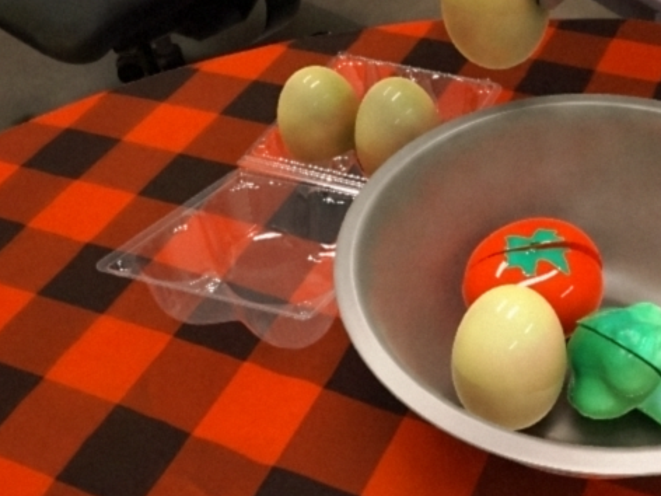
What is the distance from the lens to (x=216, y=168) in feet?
1.620

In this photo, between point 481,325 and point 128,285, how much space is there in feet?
0.664

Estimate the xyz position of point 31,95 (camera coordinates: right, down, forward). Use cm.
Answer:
(-66.2, -34.1, 204.6)

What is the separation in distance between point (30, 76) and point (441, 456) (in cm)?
198.1

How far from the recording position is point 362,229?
0.329 meters

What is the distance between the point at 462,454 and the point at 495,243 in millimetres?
91

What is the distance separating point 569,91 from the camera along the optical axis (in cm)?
50.1

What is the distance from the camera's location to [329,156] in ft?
1.448

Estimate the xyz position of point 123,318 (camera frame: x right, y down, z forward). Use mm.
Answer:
(-96, 34, 418)

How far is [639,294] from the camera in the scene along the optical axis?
37.4 cm

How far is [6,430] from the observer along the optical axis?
38.1 cm

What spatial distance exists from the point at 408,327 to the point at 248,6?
1219mm

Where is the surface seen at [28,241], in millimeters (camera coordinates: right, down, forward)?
(-155, -3, 470)

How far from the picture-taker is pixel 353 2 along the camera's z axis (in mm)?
2189

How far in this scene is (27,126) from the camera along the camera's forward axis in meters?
0.550

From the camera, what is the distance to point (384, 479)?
33.1 cm

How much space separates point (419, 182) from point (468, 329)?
0.080m
